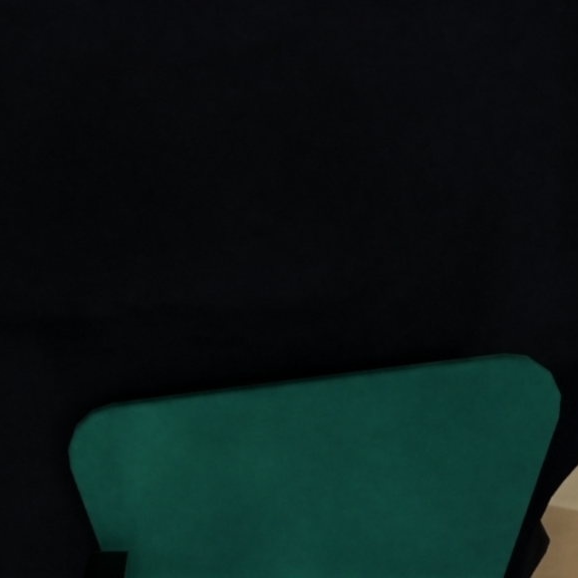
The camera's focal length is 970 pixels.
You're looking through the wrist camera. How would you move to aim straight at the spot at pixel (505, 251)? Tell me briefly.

Roughly 22 millimetres right and 51 millimetres up.

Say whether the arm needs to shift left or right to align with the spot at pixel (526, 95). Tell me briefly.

Right, I think.

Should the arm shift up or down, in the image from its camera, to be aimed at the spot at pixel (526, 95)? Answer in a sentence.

Camera frame says up.

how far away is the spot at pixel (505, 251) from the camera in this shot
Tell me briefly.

173 millimetres or so.

